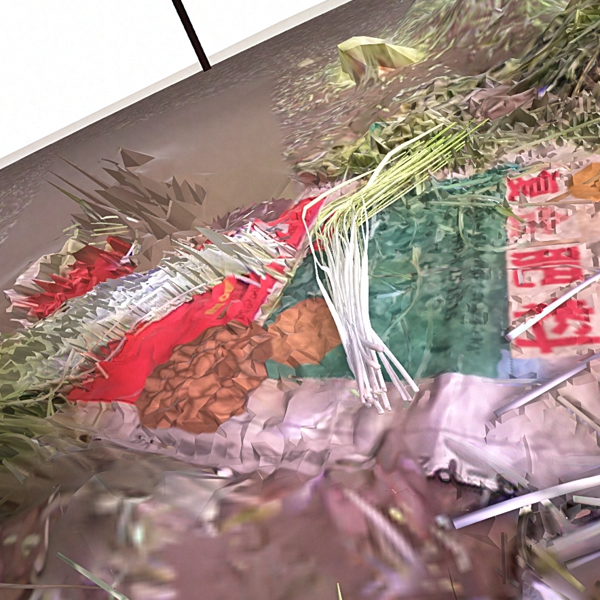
How far is the loose pale stalk at (529, 397) from where the picture was taken in mm?
Answer: Roughly 338 millimeters.
Would you say the spot at (110, 337) or the spot at (87, 419) is farther from the camera?
Answer: The spot at (110, 337).
does the spot at (425, 488) sit further than 180 millimeters away from the lens
Answer yes or no.
Answer: Yes.
State how much farther from the camera the spot at (467, 151) is than the spot at (433, 249). Measure in mm.
Answer: Roughly 117 millimeters.
I'm checking: the spot at (301, 474) further than 170 millimeters from the camera? Answer yes or no.
Answer: Yes.
Can you estimate how far the loose pale stalk at (529, 397) is from the spot at (110, 337) in mm?
Answer: Roughly 548 millimeters.
